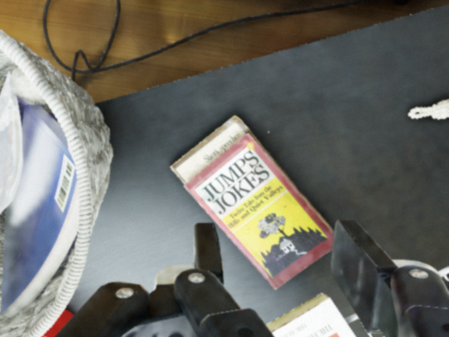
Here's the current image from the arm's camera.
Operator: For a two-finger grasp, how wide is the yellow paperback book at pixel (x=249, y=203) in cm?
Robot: Looks like 10.4cm.
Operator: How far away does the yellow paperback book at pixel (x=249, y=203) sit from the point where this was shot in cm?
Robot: It's about 56.3cm away.
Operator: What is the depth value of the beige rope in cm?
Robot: 53.7cm.
